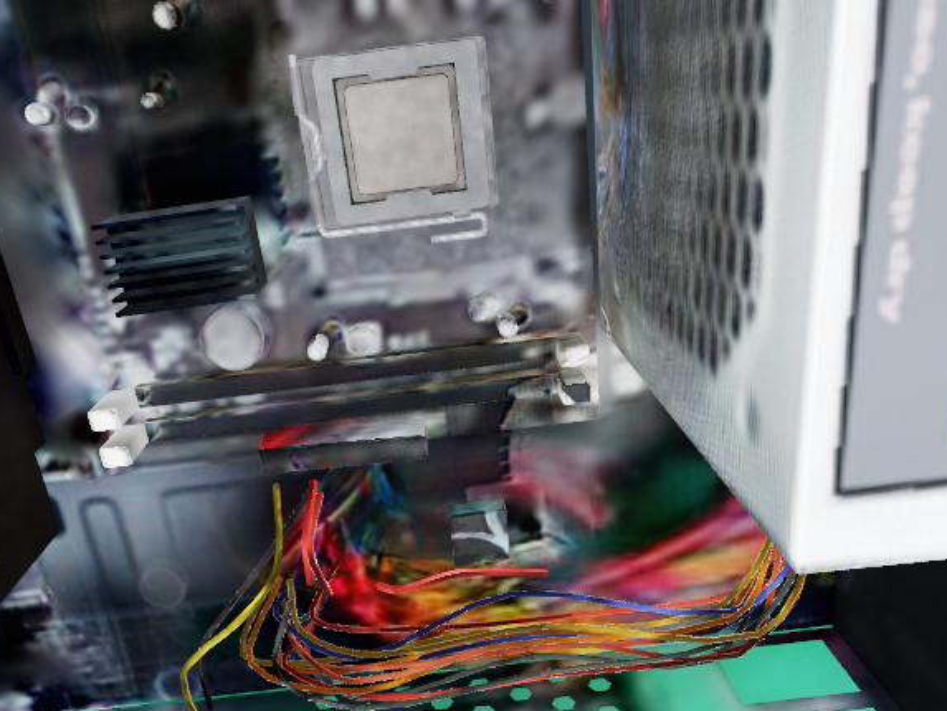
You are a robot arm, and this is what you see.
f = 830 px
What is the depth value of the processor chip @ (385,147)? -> approximately 23.9 cm
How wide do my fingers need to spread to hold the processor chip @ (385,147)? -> approximately 3.4 cm
